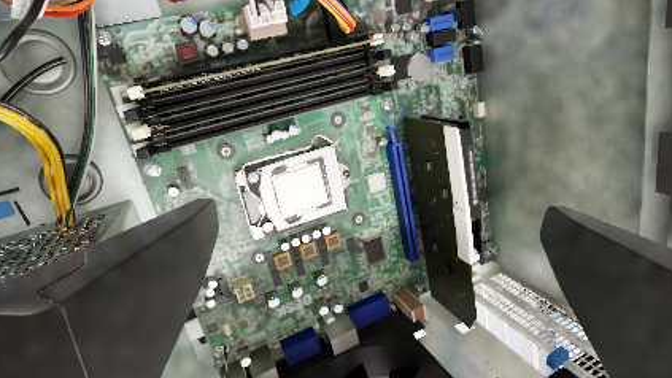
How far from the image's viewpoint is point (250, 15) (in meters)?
0.216

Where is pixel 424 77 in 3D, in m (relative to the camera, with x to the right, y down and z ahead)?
(0.063, -0.079, 0.277)

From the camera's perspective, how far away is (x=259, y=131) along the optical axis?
9.80 inches

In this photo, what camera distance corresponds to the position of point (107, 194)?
233 millimetres

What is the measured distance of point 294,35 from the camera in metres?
0.241

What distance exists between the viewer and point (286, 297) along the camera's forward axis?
0.287m

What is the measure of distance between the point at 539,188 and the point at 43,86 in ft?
1.005

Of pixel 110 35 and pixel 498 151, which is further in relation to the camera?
pixel 498 151

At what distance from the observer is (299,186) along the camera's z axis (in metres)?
0.260

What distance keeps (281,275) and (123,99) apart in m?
0.147

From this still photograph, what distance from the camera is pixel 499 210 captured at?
32.6 centimetres

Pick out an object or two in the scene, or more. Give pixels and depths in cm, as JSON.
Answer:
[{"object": "processor chip", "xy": [293, 186], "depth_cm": 25.8}, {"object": "installed ram module", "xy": [193, 78], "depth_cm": 20.8}]

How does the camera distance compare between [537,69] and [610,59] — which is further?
[537,69]

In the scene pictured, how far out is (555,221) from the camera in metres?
0.099

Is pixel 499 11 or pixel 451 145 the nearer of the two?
pixel 451 145

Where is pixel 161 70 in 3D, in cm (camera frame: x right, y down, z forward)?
(-9.6, -6.5, 22.0)

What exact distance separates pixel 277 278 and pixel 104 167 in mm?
127

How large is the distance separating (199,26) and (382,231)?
7.24 inches
